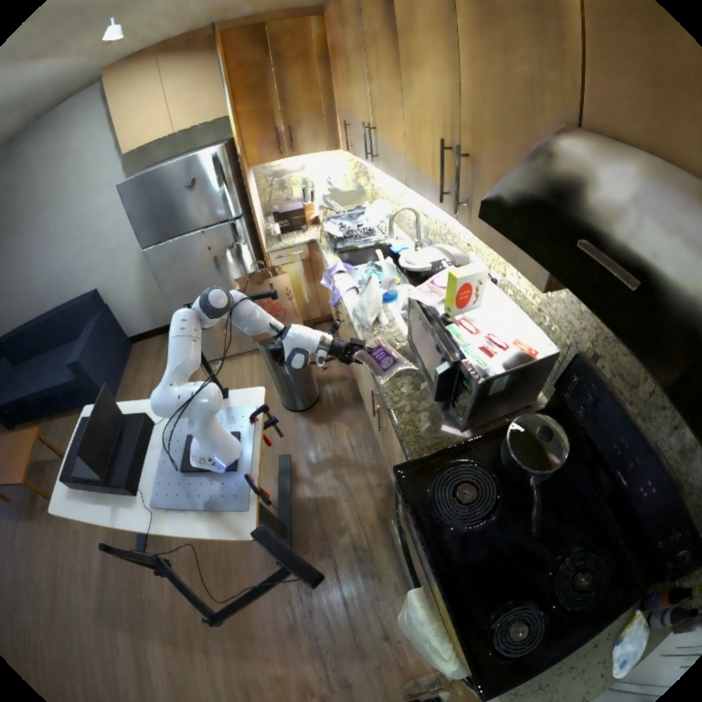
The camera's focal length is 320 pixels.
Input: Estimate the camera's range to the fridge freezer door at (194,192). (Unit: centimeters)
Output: 165cm
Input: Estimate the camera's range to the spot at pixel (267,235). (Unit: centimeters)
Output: 236cm
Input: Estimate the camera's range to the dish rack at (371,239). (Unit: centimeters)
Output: 204cm
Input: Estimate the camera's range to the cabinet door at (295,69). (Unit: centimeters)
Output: 152cm
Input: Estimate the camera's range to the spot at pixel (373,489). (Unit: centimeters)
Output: 175cm
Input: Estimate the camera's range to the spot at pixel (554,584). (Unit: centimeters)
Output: 57cm
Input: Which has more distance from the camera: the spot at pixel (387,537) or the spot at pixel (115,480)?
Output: The spot at pixel (387,537)
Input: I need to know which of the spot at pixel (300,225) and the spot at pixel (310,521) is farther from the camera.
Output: The spot at pixel (300,225)
